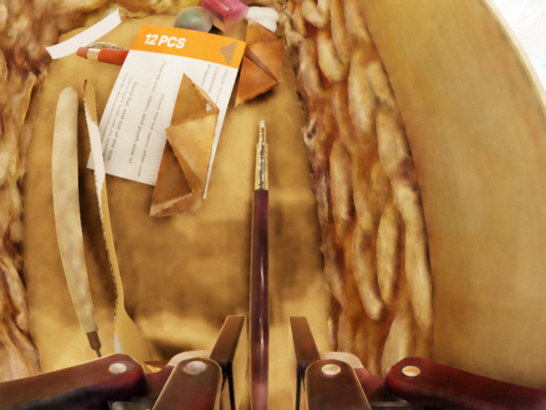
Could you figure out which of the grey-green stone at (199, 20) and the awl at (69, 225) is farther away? The grey-green stone.
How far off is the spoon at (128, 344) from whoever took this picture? 88 millimetres.
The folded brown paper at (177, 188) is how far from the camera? 109 millimetres.
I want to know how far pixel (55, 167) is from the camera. 86 millimetres.
